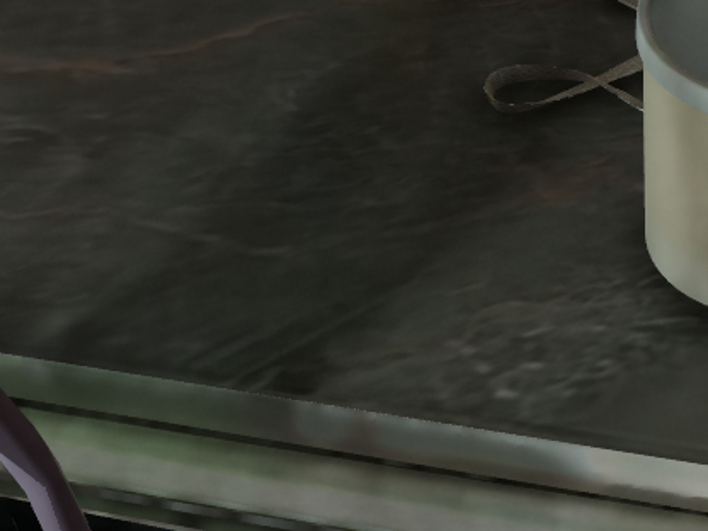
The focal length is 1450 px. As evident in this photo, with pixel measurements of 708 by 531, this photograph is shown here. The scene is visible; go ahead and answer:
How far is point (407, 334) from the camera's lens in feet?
1.29

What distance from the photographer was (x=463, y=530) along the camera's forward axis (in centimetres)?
37.3

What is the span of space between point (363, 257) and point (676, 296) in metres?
0.09

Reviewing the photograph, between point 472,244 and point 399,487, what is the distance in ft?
0.24

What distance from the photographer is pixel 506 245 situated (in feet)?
1.35

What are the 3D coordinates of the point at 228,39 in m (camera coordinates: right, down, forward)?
(-0.042, -0.076, 0.501)

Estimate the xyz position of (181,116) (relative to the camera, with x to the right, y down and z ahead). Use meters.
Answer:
(-0.055, -0.048, 0.476)

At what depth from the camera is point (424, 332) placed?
39.3 centimetres

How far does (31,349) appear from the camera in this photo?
1.353ft

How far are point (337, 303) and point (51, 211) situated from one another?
0.332 feet

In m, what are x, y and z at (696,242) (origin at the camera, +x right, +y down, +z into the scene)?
(0.086, -0.006, 0.359)

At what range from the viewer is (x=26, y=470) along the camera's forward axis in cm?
23.7

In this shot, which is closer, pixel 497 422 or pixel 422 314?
pixel 497 422

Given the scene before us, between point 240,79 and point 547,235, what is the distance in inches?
5.06

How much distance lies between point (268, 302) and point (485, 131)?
0.09 meters

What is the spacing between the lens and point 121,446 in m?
0.41

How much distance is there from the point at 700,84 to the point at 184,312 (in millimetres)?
163

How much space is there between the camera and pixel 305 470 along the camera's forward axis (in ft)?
1.30

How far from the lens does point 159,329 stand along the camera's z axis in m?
0.41
